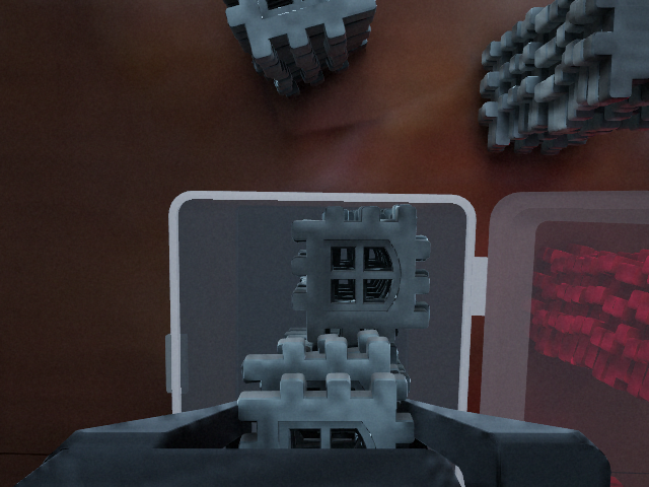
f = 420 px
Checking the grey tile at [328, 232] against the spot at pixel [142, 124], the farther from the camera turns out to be the spot at pixel [142, 124].
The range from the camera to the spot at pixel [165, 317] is 9.0 inches.
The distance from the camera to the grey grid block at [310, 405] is 5.0 inches.
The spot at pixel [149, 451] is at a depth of 2.8 inches.
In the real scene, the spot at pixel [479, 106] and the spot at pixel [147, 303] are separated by 8.1 inches, point to point.
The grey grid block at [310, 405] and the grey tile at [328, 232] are 2.5 inches apart.
